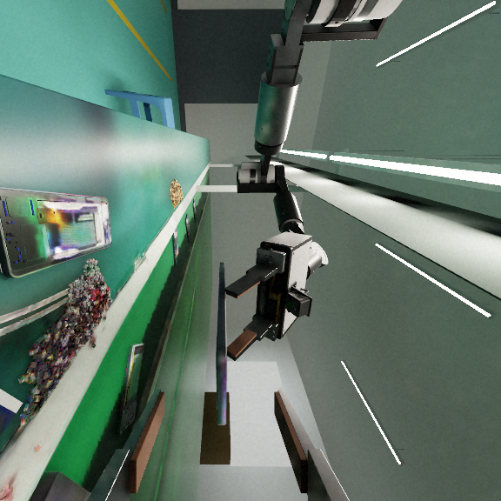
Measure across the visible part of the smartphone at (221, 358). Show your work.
True size ≈ 16.7 cm
Edges: (221, 262), (221, 425)
Size in the image = 425 - 262 = 163 px
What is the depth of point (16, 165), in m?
0.19
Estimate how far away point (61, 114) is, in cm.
23.9
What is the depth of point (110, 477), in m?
0.08
